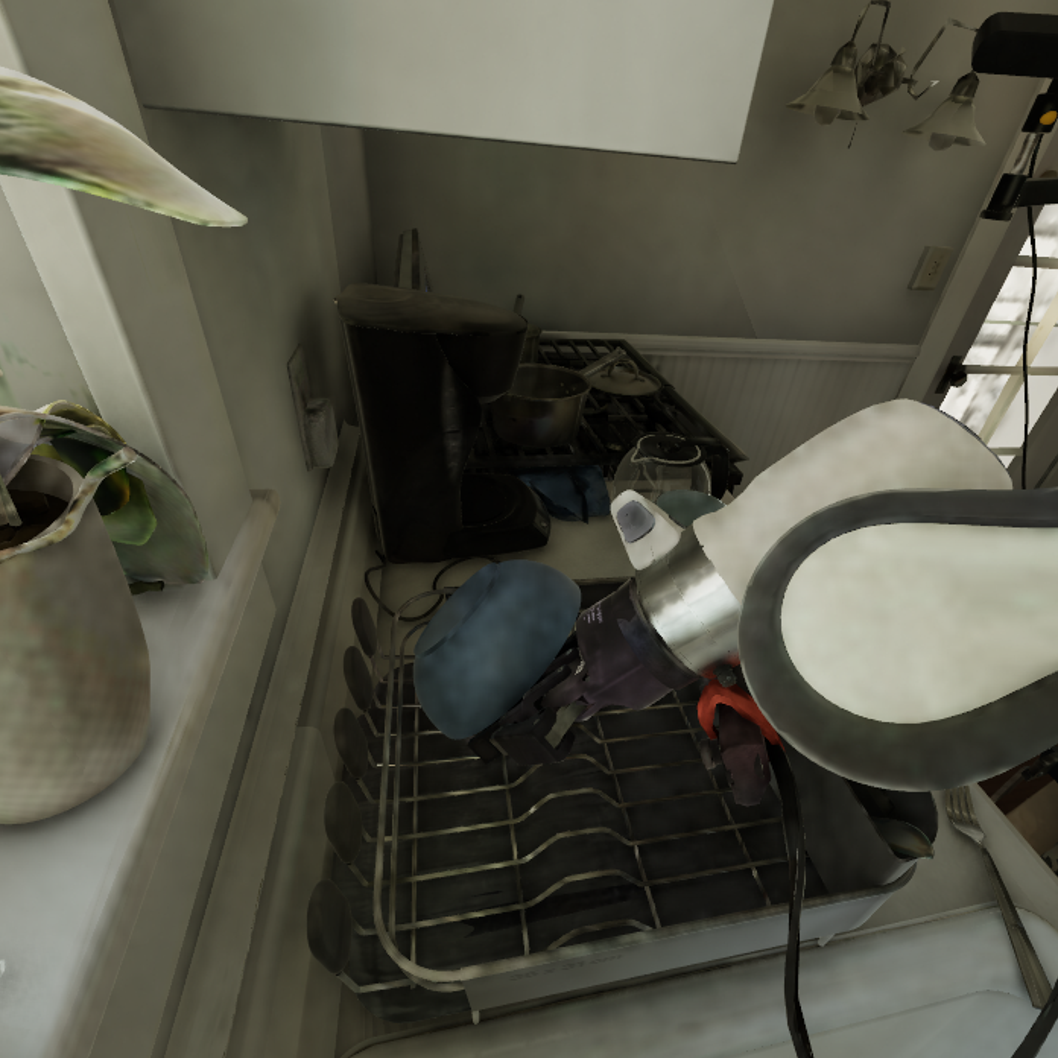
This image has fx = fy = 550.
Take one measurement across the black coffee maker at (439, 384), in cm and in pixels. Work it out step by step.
True span ≈ 32.8 cm
Edges: (428, 292), (460, 557)
Span in pixels = sqrt((460 - 428)^2 + (557 - 292)^2) = 267 px
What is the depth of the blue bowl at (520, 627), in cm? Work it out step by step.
True span ≈ 15.2 cm
Edges: (427, 714), (555, 568)
Span in pixels = sqrt((555 - 427)^2 + (714 - 568)^2) = 194 px
Distance = focal length * true span / span in pixels = 550 * 15.2 / 194 = 43.1 cm
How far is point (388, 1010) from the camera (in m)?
0.34
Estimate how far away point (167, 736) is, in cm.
22.6
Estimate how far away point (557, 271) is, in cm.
152.7
